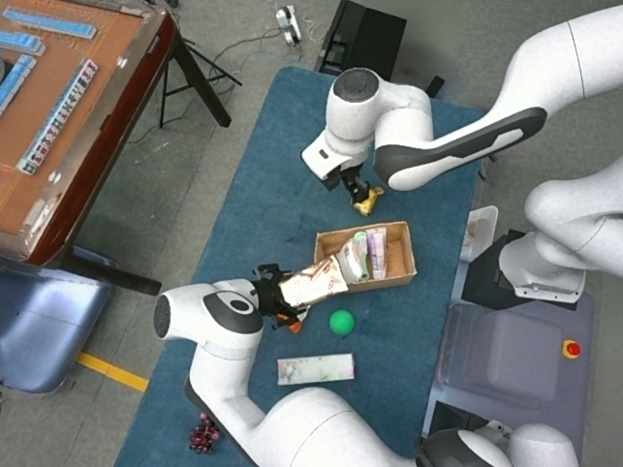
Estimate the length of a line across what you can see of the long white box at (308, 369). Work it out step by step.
True span ≈ 19.1 cm
Opposite edges: (278, 372), (353, 366)
Apparent span = √((353 − 278)² + (372 − 366)²) = 75 px
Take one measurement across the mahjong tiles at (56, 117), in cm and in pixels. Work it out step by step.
True span ≈ 43.0 cm
Opposite edges: (24, 171), (91, 62)
Apparent span = √((91 − 24)² + (171 − 62)²) = 128 px
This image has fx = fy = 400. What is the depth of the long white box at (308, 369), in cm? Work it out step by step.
Depth = focal length × true span ÷ apparent span = 400 × 19.1 ÷ 75 = 101.9 cm
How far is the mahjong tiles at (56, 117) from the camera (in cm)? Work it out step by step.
Depth = focal length × true span ÷ apparent span = 400 × 43.0 ÷ 128 = 134.4 cm
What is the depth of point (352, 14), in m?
2.376
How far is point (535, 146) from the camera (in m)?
2.051
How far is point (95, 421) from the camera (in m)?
1.750
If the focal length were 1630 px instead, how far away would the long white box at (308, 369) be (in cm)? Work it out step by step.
Depth = focal length × true span ÷ apparent span = 1630 × 19.1 ÷ 75 = 415.1 cm
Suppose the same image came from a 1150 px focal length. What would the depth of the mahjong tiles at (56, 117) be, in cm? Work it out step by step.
Depth = focal length × true span ÷ apparent span = 1150 × 43.0 ÷ 128 = 386.3 cm
